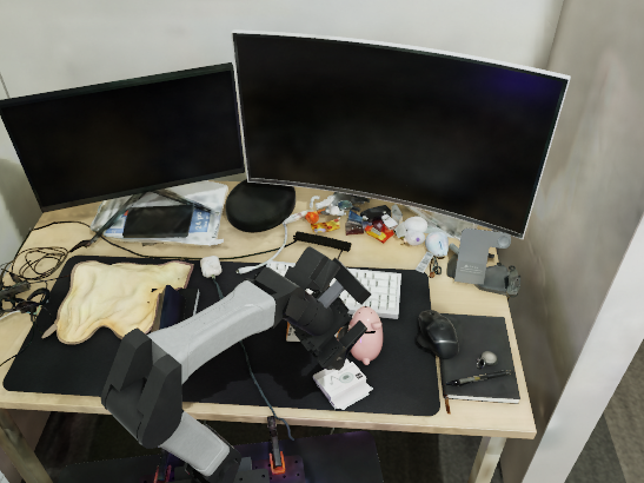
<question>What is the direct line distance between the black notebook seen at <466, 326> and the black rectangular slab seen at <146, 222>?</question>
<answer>2.7 feet</answer>
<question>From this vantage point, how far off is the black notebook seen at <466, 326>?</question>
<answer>4.4 feet</answer>
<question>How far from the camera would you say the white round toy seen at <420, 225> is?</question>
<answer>5.1 feet</answer>
